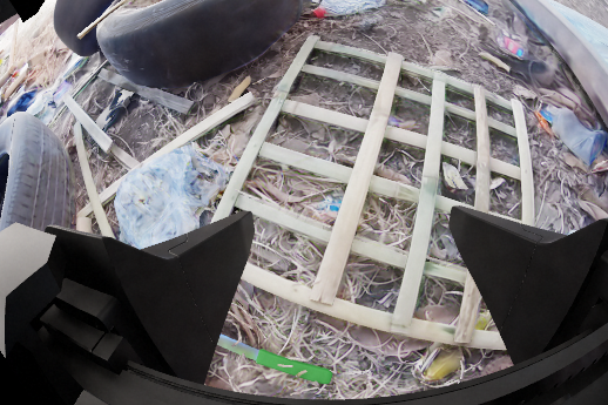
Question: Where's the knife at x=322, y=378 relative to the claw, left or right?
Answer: left

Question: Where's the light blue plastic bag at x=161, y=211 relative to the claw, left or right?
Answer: left

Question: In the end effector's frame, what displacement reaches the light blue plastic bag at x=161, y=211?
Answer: left by 30.8 centimetres; down by 12.6 centimetres; forward by 25.7 centimetres

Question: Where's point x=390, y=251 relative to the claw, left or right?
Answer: right

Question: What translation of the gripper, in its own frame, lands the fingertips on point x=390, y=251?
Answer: right by 6.9 centimetres; down by 15.3 centimetres; forward by 20.2 centimetres

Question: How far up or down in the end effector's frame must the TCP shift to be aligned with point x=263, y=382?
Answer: down by 30.5 centimetres

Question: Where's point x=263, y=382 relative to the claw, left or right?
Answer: left

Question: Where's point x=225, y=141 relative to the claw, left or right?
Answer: left

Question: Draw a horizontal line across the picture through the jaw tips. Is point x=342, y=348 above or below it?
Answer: below

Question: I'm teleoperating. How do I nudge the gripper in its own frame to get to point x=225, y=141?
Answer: left by 20.3 centimetres; down by 2.3 centimetres; forward by 35.1 centimetres

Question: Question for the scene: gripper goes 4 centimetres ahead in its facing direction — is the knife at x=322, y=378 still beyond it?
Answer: yes

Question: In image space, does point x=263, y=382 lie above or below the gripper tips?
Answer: below

